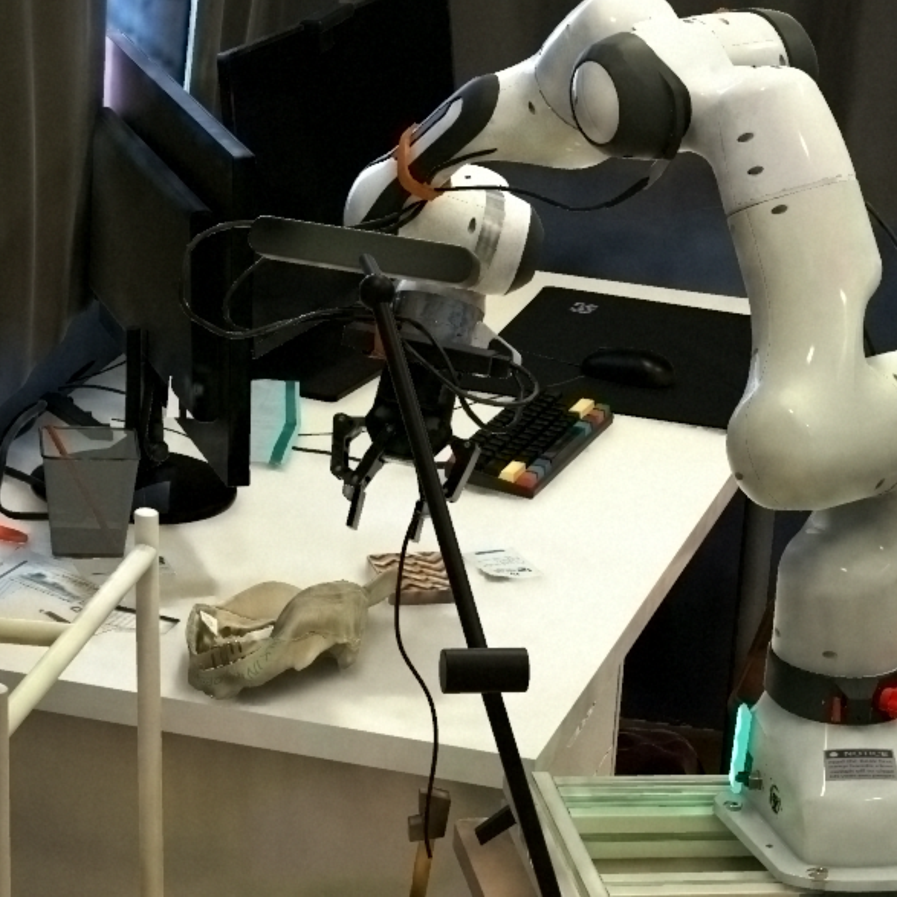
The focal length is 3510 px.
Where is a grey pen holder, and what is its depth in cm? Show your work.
Position in the image: (100, 509)
Edges: (89, 426), (89, 557)
Apparent span = 557 - 426 = 131 px
Real span ≈ 13.8 cm
Distance = focal length · real span / apparent span = 3510 · 13.8 / 131 = 369.8 cm
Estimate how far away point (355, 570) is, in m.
3.493
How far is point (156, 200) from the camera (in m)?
3.498
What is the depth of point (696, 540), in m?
3.703
